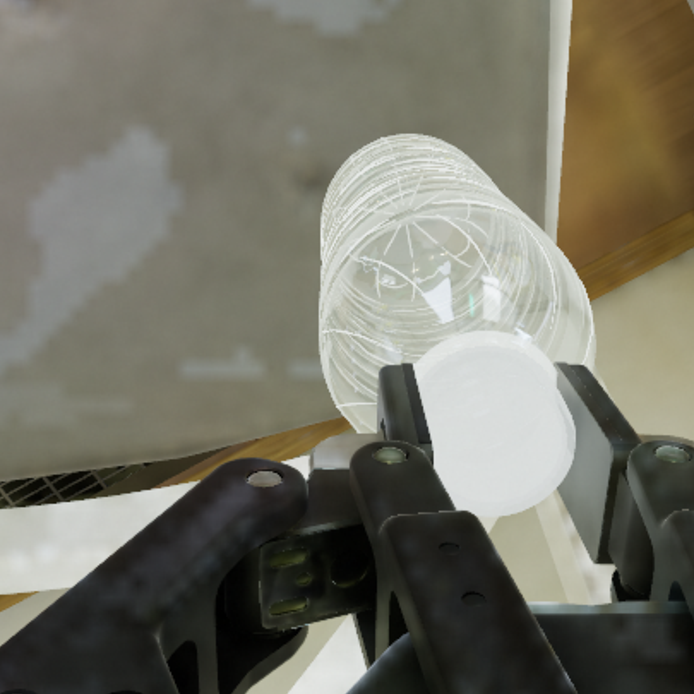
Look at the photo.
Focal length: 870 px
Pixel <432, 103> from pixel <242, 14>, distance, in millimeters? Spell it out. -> seventy-nine millimetres
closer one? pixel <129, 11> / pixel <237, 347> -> pixel <129, 11>
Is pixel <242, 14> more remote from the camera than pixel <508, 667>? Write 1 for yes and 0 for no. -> 1
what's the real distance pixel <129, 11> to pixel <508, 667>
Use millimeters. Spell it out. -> three hundred three millimetres
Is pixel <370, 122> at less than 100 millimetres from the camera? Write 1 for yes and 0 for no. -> 0
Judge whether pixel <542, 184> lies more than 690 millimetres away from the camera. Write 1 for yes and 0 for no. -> 0
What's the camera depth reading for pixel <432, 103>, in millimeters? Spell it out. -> three hundred thirty-eight millimetres
